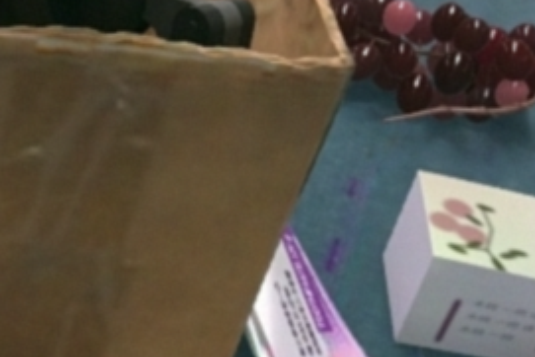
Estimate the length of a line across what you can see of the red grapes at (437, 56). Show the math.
Real size ≈ 6.4 cm
Edges: (424, 116), (449, 2)
Apparent size = √((449 − 424)² + (116 − 2)²) = 117 px
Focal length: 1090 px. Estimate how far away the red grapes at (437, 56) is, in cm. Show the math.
Distance = focal length × real size ÷ apparent size = 1090 × 6.4 ÷ 117 = 59.6 cm
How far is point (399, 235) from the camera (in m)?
0.48
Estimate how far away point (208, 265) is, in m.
0.32
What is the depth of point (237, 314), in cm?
34.4
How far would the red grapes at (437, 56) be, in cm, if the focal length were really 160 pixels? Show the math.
Distance = focal length × real size ÷ apparent size = 160 × 6.4 ÷ 117 = 8.8 cm
